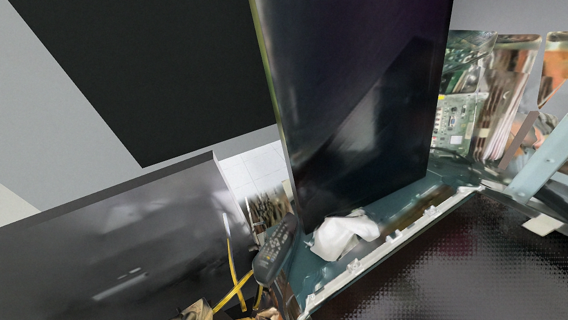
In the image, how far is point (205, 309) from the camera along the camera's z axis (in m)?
0.394

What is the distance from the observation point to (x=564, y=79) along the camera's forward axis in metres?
0.388

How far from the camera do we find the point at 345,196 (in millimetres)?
484

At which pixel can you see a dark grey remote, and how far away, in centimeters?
[267,255], 43.8 centimeters

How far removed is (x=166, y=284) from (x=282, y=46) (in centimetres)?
75.7

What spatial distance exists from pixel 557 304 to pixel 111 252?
865 mm

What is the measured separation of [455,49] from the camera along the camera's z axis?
0.477m

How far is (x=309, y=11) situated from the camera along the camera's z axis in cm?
29.7

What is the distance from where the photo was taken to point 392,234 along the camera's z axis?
38.3cm

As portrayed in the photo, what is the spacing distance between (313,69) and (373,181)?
324 mm

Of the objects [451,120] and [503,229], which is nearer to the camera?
[503,229]

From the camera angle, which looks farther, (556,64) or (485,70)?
(485,70)

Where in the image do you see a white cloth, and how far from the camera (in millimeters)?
[329, 245], 425 millimeters

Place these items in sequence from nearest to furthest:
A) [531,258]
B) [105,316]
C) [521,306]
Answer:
1. [521,306]
2. [531,258]
3. [105,316]

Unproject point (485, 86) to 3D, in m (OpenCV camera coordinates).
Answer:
(0.538, -0.195, 0.511)

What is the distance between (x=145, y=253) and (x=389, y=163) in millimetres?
713

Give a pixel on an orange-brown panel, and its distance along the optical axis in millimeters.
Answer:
(549,80), 407 millimeters

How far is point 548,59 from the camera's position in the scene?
15.51 inches

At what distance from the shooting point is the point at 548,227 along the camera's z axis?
1.062ft

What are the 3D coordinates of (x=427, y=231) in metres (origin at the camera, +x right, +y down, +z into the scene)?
(0.278, 0.139, 0.368)
